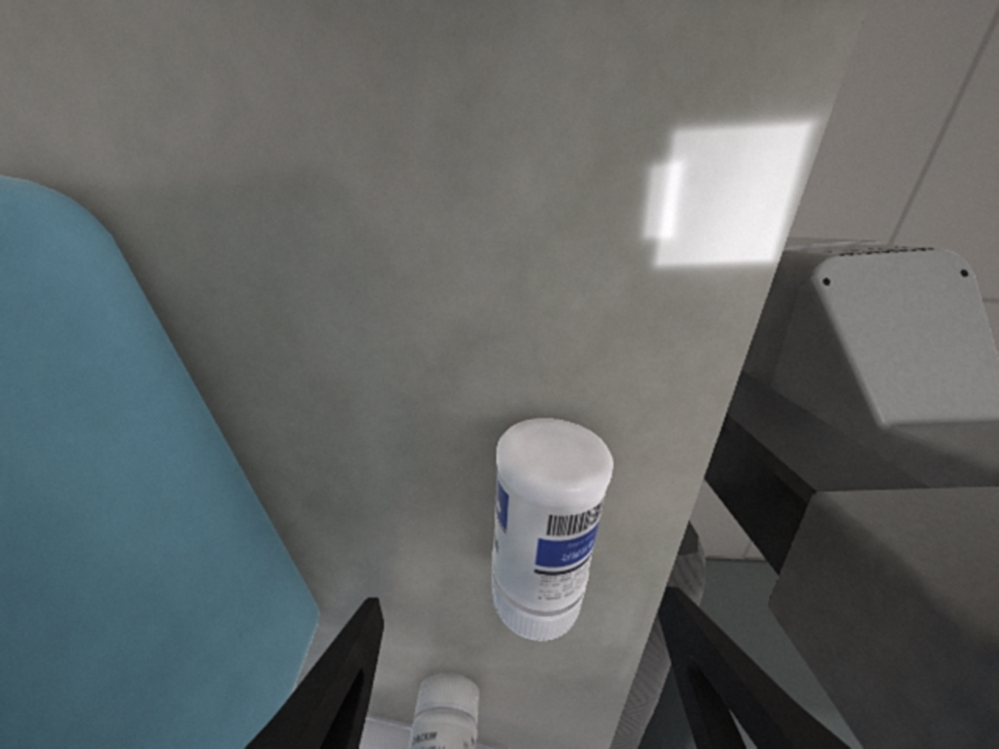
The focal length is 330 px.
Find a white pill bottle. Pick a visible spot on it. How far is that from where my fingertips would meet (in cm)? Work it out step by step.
Where the fingertips would meet: pixel (521, 604), depth ≈ 9.9 cm
White pill bottle: pixel (542, 515), depth ≈ 11.6 cm
Forward = object depth - fingertip depth = 11.6 - 9.9 = 1.7 cm
Right of the fingertips ≈ 0.8 cm
Down from the fingertips ≈ -1.9 cm
Distance = sqrt(forward^2 + right^2 + down^2) = sqrt(1.7^2 + 0.8^2 + (-1.9)^2) = 2.7 cm
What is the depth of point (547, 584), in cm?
13.0
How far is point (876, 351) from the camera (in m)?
0.449
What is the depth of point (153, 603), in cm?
11.6
